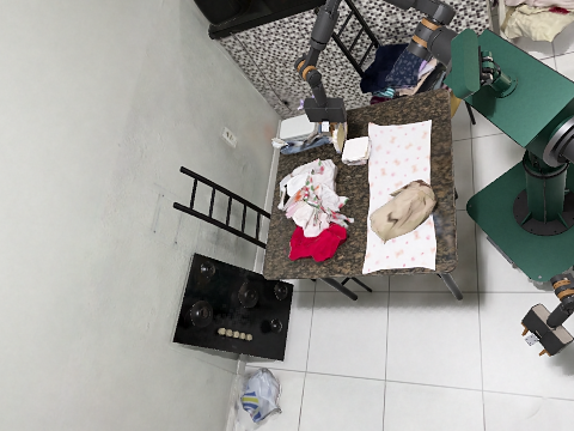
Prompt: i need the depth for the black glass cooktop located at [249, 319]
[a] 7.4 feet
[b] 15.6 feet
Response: [a]

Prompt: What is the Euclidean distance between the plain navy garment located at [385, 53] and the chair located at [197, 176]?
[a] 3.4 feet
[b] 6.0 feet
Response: [a]

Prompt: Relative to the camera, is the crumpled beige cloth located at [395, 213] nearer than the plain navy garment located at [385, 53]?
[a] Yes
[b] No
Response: [a]

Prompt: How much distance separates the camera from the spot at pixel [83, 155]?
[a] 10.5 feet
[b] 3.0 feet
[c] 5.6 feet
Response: [c]

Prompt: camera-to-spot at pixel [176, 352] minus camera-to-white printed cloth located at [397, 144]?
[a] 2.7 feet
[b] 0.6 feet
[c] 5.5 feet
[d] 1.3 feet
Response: [d]

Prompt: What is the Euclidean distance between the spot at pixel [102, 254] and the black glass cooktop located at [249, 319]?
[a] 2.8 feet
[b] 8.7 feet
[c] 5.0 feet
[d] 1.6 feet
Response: [a]

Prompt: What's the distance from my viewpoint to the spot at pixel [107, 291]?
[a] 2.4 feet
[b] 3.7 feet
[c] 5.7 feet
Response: [c]

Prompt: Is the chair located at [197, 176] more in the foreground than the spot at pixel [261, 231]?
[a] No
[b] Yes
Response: [b]

